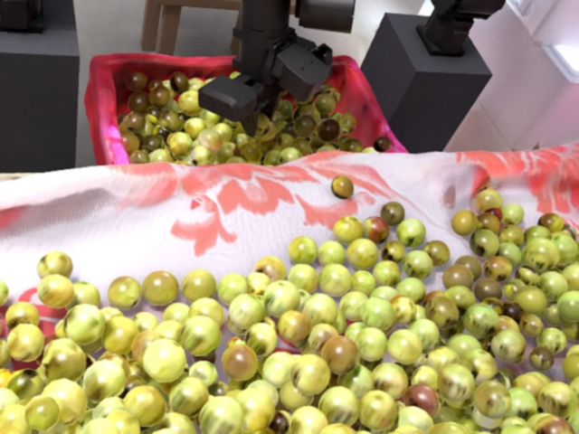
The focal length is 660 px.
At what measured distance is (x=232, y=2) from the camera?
116.8cm

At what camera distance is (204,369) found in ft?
1.794

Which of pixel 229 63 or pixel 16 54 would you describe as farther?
pixel 229 63

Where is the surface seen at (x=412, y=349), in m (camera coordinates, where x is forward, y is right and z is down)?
(0.589, 0.110, 0.119)

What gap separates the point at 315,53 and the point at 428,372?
0.398m

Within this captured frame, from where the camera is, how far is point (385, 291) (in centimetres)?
67.5

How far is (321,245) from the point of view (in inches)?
27.65

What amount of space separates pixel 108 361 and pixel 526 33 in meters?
0.959

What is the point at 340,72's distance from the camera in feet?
3.344

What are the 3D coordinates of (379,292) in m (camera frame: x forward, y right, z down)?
(0.676, 0.092, 0.078)

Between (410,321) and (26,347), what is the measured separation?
351mm

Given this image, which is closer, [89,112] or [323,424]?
[323,424]

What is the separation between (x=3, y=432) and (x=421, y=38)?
32.71 inches

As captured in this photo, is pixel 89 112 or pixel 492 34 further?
pixel 492 34

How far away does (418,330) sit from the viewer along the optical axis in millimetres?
640

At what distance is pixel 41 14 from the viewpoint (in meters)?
0.816

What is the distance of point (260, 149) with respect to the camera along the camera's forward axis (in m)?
0.930
